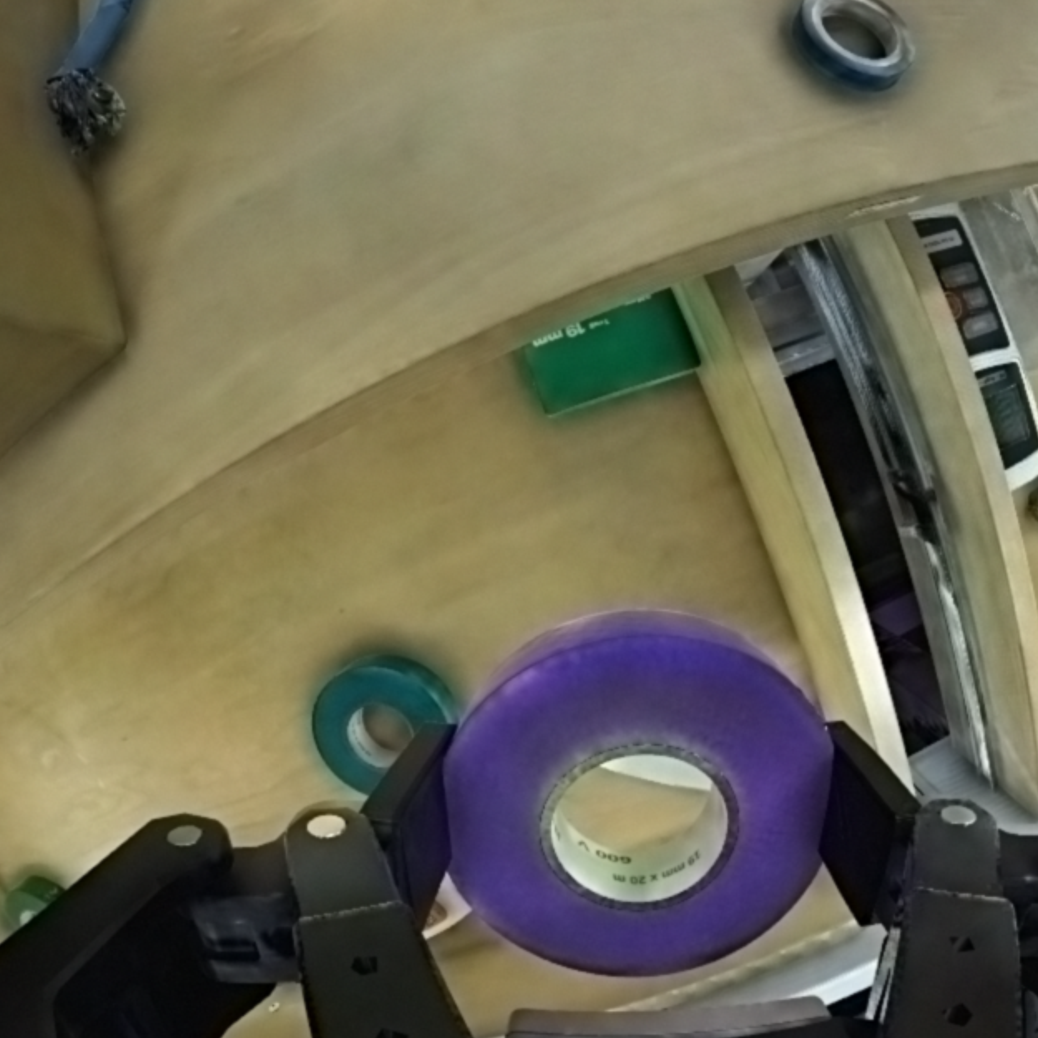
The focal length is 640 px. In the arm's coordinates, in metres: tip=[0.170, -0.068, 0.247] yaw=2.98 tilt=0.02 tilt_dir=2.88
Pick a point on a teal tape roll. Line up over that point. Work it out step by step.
Teal tape roll: at (359, 766)
Spot straight below the gripper: (608, 585)
Offset right in the image ≈ -0.125 m
Offset up in the image ≈ -0.087 m
Image right, in the arm's axes = (cos(yaw), sin(yaw)) = (cos(2.98), sin(2.98)) = (-0.987, 0.161)
Image up, in the arm's axes = (-sin(yaw), cos(yaw)) = (-0.161, -0.987)
Move = offset right × image right + offset up × image up = -0.125 × (-0.987, 0.161) + (-0.087) × (-0.161, -0.987) = (0.137, 0.066) m
Goal = tip + move = (0.170, -0.068) + (0.137, 0.066) = (0.307, -0.002) m
Length of the move = √(0.137² + 0.066²) = 0.152 m
Lined up already (within 0.02 m)? 0.152 ≥ 0.02, so no
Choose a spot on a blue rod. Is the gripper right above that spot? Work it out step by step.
Blue rod: at (73, 112)
Spot straight below the gripper: (608, 585)
Offset right in the image ≈ -0.158 m
Offset up in the image ≈ 0.172 m
Image right, in the arm's axes = (cos(yaw), sin(yaw)) = (cos(2.98), sin(2.98)) = (-0.987, 0.161)
Image up, in the arm's axes = (-sin(yaw), cos(yaw)) = (-0.161, -0.987)
Move = offset right × image right + offset up × image up = -0.158 × (-0.987, 0.161) + 0.172 × (-0.161, -0.987) = (0.128, -0.195) m
Goal = tip + move = (0.170, -0.068) + (0.128, -0.195) = (0.298, -0.263) m
Length of the move = √(0.128² + (-0.195)²) = 0.233 m
Lined up (within 0.02 m)? 0.233 ≥ 0.02, so no
